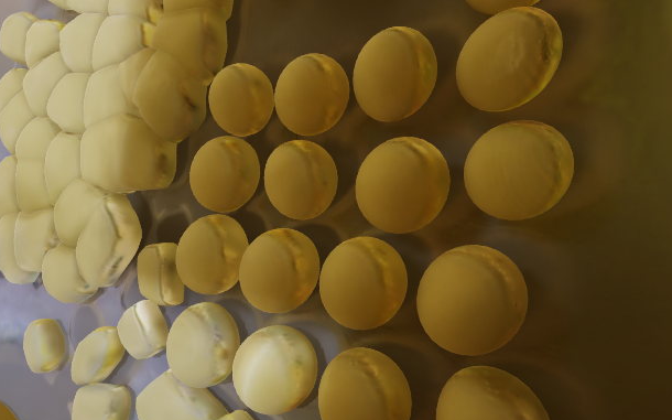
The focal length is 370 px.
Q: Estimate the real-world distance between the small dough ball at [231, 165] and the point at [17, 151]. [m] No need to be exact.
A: approx. 0.25 m
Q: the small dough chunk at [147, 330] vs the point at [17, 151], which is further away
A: the point at [17, 151]
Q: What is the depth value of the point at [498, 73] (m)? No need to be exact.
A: approx. 0.17 m
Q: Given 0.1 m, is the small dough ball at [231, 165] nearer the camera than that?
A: no
